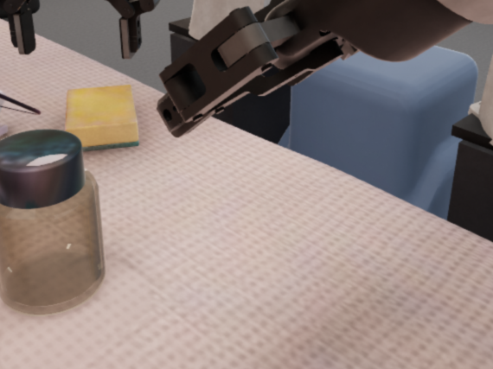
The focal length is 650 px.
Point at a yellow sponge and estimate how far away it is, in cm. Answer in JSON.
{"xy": [106, 111], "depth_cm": 67.9}
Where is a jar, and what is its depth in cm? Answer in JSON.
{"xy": [56, 277], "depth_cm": 43.6}
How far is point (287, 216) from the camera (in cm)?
56.8
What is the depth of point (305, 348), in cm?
43.0
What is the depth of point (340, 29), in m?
0.264
